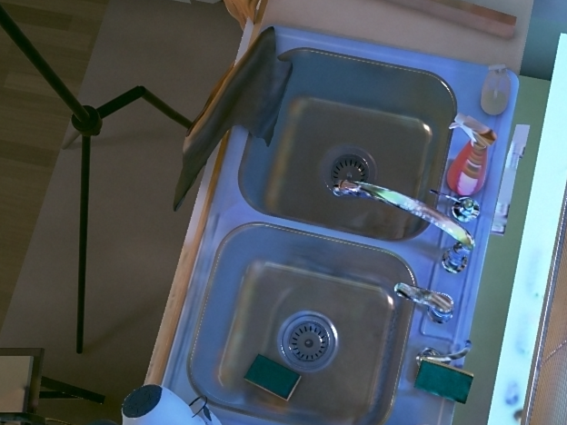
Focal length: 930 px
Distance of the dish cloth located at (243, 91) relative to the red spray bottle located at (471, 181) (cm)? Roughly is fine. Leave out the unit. 50
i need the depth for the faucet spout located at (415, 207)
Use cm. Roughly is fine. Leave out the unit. 154
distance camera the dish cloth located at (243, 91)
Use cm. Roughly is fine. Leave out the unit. 190
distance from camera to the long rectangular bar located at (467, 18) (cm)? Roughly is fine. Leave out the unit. 190
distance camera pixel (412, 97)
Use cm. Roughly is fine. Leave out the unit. 201
